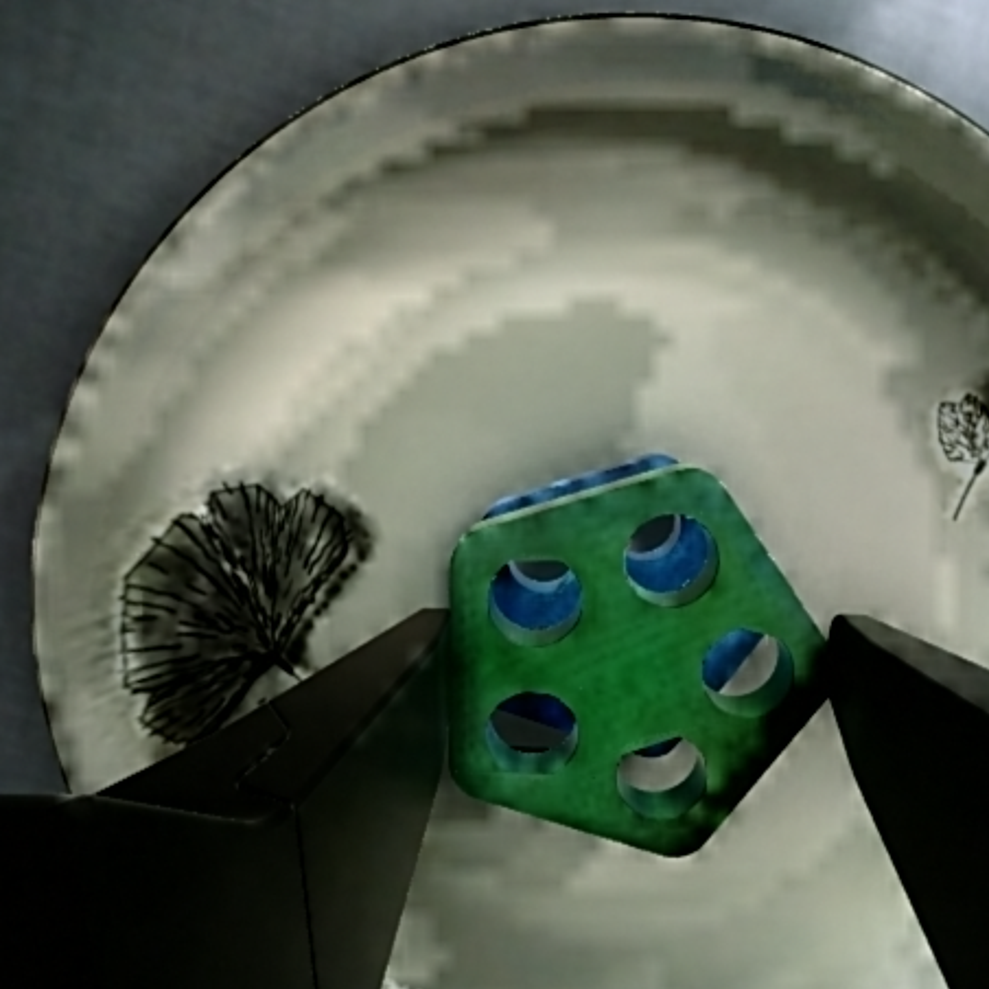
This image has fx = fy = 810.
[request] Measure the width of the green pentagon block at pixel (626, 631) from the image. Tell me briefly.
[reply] About 0.050 m, judging by the image.
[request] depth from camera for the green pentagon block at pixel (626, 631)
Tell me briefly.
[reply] Looks like 0.105 m.
